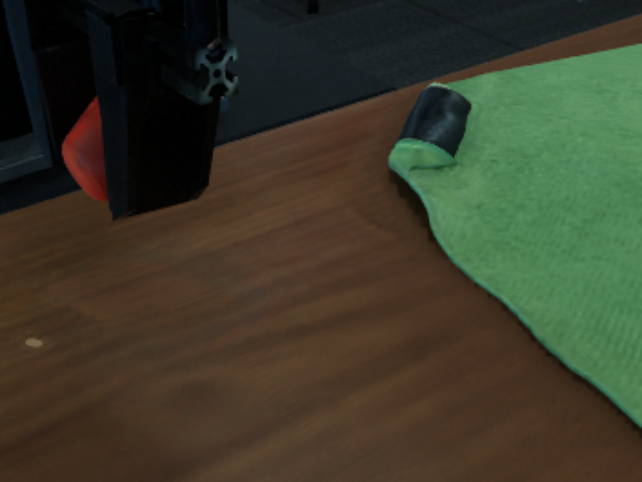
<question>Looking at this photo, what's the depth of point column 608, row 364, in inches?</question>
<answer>11.8 inches</answer>
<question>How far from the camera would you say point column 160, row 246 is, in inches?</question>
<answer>14.0 inches</answer>
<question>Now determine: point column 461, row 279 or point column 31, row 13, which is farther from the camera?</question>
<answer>point column 461, row 279</answer>
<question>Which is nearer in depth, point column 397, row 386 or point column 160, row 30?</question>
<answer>point column 160, row 30</answer>
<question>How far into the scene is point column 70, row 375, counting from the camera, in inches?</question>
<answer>11.7 inches</answer>
